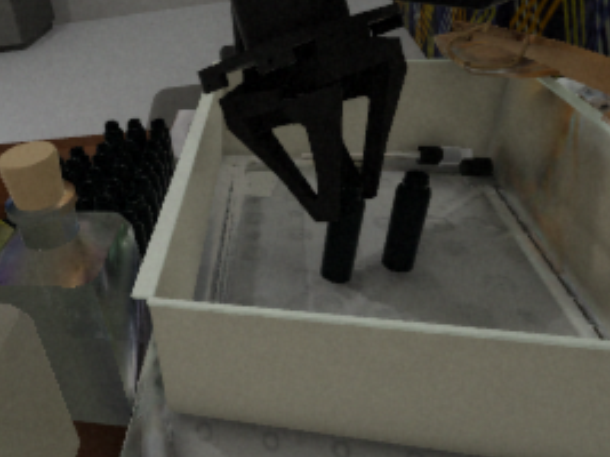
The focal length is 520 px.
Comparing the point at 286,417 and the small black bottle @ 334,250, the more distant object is the small black bottle @ 334,250.
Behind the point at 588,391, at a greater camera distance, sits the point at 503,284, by 5.7 in.
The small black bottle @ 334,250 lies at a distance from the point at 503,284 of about 4.1 in.
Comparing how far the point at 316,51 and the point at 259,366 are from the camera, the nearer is the point at 259,366.
